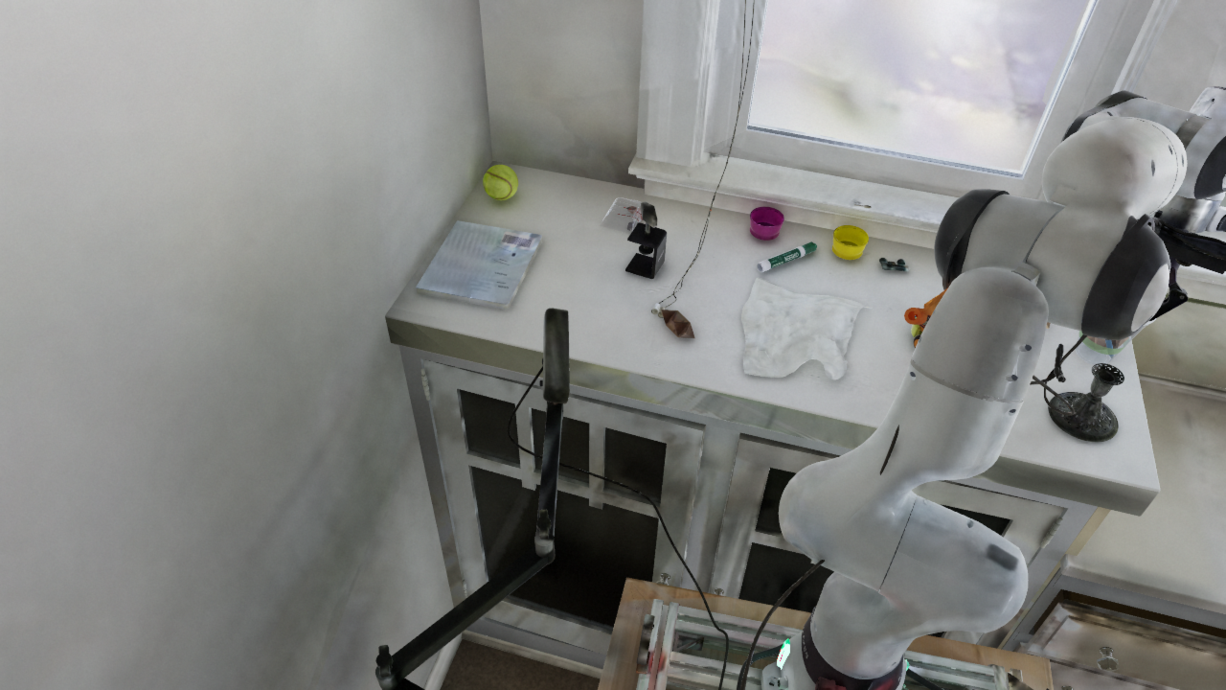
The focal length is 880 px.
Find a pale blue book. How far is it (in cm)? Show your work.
Location: (495, 256)
Opposite edges: (434, 256), (526, 272)
Size in pixels = sqrt((526 - 434)^2 + (272 - 256)^2) = 93 px
Real size ≈ 15.9 cm
Depth = focal length * real size / size in pixels = 880 * 15.9 / 93 = 150.5 cm
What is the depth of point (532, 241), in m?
1.51
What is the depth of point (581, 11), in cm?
144.5
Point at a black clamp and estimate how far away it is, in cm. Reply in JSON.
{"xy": [645, 234], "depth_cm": 143.5}
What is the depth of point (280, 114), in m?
1.01
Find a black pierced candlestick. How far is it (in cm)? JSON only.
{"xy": [1080, 406], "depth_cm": 125.0}
